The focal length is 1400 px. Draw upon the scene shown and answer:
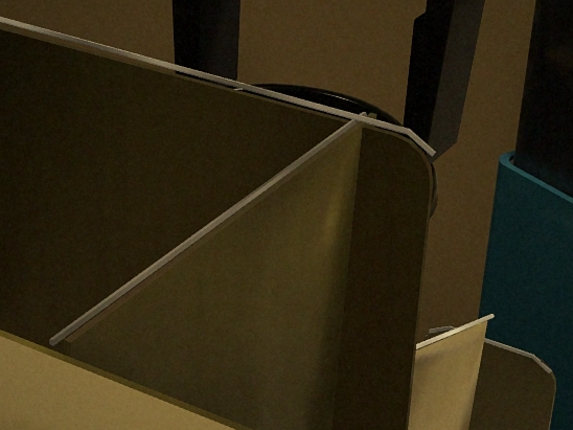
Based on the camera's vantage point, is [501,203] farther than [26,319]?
Yes

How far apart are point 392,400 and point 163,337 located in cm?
9.0

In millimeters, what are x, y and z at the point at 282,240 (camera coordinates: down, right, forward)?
(5, -1, 271)

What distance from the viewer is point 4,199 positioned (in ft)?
1.16

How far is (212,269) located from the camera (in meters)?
0.25

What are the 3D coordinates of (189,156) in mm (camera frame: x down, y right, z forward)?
(-13, -22, 316)

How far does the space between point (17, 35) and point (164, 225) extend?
5.6 centimetres

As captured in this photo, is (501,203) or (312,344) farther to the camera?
(501,203)

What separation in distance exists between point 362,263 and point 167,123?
0.178 feet

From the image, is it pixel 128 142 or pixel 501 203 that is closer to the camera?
pixel 128 142

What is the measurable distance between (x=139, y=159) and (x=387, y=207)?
0.06 meters

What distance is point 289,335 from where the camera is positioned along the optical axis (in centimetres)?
28.8

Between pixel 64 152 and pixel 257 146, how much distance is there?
5.6 cm

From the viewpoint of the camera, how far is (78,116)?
1.076 ft

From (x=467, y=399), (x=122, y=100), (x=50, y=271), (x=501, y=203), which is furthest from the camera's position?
(x=501, y=203)

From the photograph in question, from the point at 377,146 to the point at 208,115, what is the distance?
1.63 inches

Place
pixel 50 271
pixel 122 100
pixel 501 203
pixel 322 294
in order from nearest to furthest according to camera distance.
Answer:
1. pixel 322 294
2. pixel 122 100
3. pixel 50 271
4. pixel 501 203

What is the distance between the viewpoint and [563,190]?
111.5cm

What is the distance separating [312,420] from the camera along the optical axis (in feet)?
1.03

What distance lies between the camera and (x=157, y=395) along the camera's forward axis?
0.20m

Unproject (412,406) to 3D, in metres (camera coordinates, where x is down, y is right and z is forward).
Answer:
(0.052, 0.034, 0.379)

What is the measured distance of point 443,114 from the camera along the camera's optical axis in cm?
37.5

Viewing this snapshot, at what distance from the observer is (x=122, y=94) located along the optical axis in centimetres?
31.8
